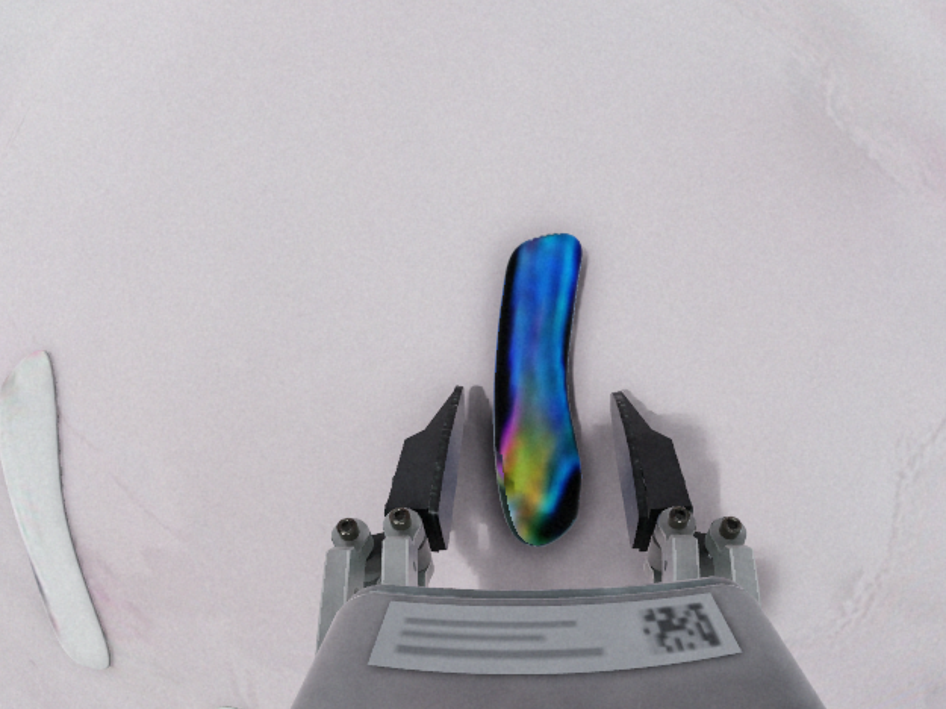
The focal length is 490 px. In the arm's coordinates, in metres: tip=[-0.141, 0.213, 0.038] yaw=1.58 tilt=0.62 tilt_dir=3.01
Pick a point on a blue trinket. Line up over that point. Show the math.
Blue trinket: at (542, 340)
Going straight down, the gripper lands at: (534, 391)
Error right in the picture: about 0.001 m
Error up in the picture: about 0.019 m
Picture right, in the arm's axes = (cos(yaw), sin(yaw)) = (cos(1.58), sin(1.58)) = (-0.009, 1.000)
Picture up, in the arm's axes = (-sin(yaw), cos(yaw)) = (-1.000, -0.009)
Move = error right * picture right + error up * picture up = 0.001 * (-0.009, 1.000) + 0.019 * (-1.000, -0.009) = (-0.019, 0.001) m
Target = tip + move = (-0.141, 0.213) + (-0.019, 0.001) = (-0.160, 0.214) m
Length of the move = sqrt((-0.019)^2 + 0.001^2) = 0.019 m
Lined up before the move (within 0.02 m)? 0.019 < 0.02, so yes
